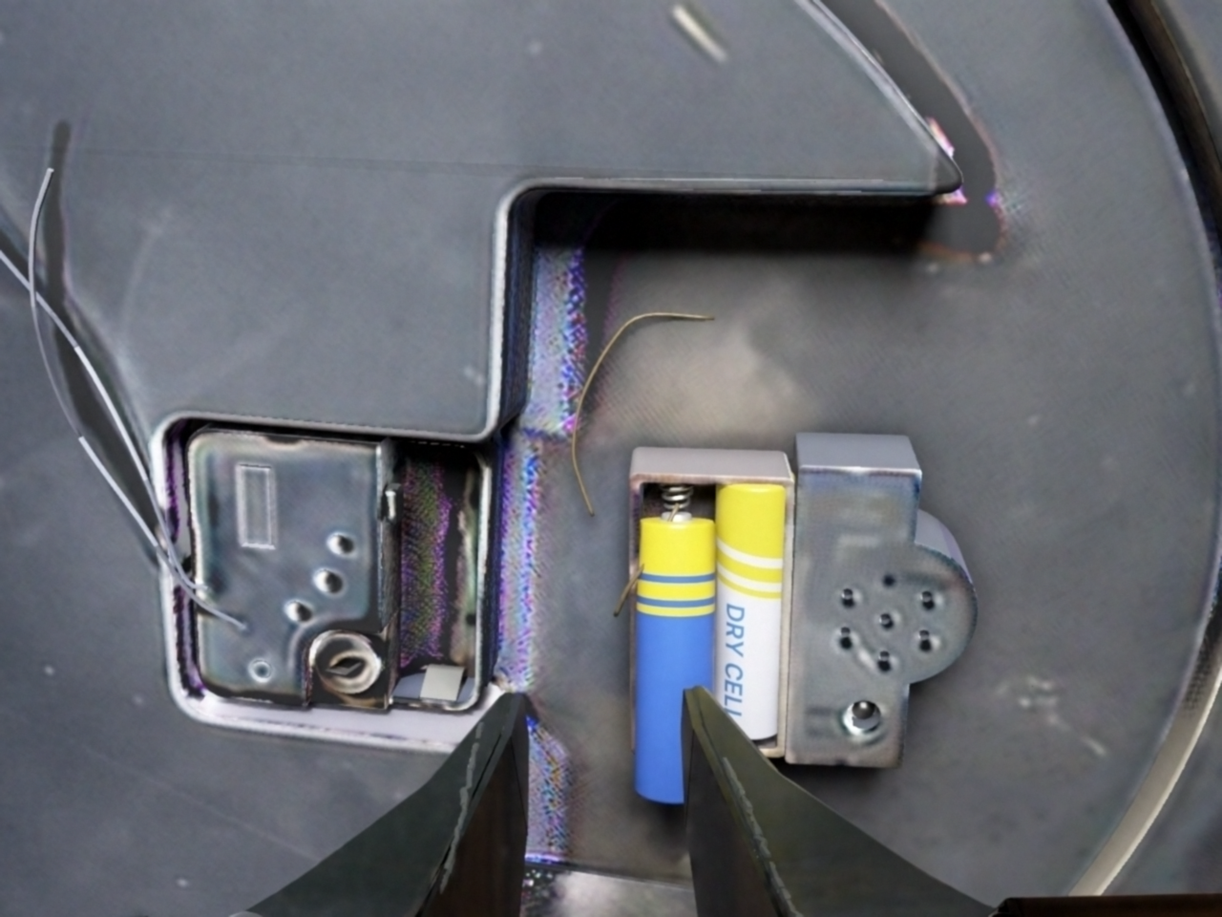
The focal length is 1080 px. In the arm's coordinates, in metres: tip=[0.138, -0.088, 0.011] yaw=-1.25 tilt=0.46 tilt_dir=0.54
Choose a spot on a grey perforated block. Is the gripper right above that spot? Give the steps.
Grey perforated block: pixel (861, 588)
Spot straight below the gripper: (630, 546)
Offset right in the picture ≈ 0.040 m
Offset up in the picture ≈ -0.007 m
Picture right, in the arm's axes = (cos(yaw), sin(yaw)) = (cos(-1.25), sin(-1.25)) = (0.315, -0.949)
Picture up, in the arm's axes = (-sin(yaw), cos(yaw)) = (0.949, 0.315)
Move = offset right × picture right + offset up × picture up = 0.040 × (0.315, -0.949) + (-0.007) × (0.949, 0.315) = (0.006, -0.040) m
New position = tip + move = (0.138, -0.088) + (0.006, -0.040) = (0.144, -0.128) m
Distance to move = √(0.006² + (-0.040)²) = 0.040 m
Lined up (within 0.02 m)? 0.040 ≥ 0.02, so no
